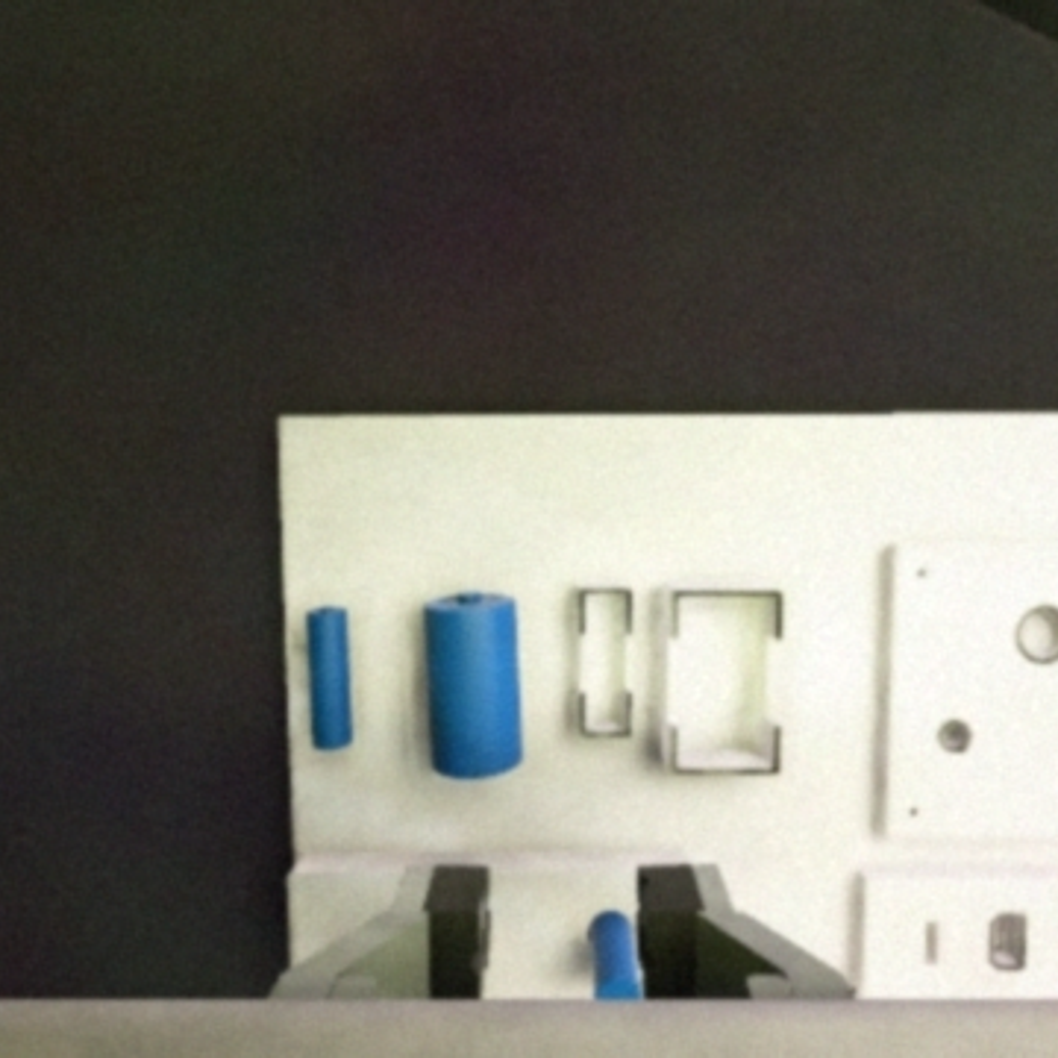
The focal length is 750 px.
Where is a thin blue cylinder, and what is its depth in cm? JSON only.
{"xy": [330, 689], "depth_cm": 27.0}
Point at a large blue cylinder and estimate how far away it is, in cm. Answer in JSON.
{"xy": [480, 727], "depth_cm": 25.3}
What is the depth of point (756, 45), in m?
0.27
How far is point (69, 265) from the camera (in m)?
0.28
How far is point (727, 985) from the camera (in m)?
0.12
